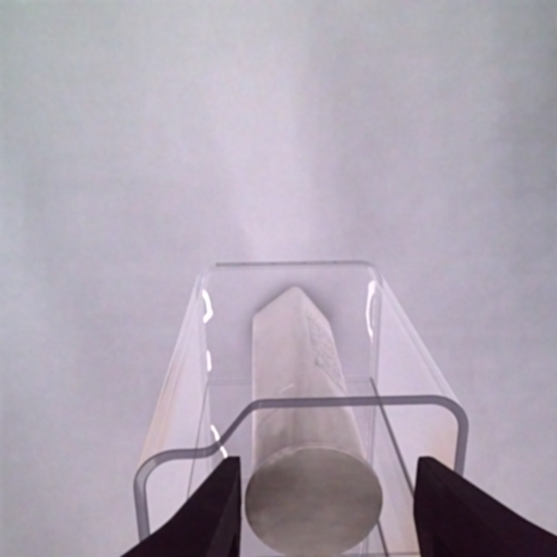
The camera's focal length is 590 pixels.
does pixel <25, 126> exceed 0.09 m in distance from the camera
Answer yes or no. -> Yes.
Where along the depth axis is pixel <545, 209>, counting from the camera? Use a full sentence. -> From the lens, pixel <545, 209> is about 0.188 m away.
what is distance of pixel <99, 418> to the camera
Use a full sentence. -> The depth of pixel <99, 418> is 0.209 m.
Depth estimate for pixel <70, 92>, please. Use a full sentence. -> The camera sees pixel <70, 92> at a depth of 0.172 m.
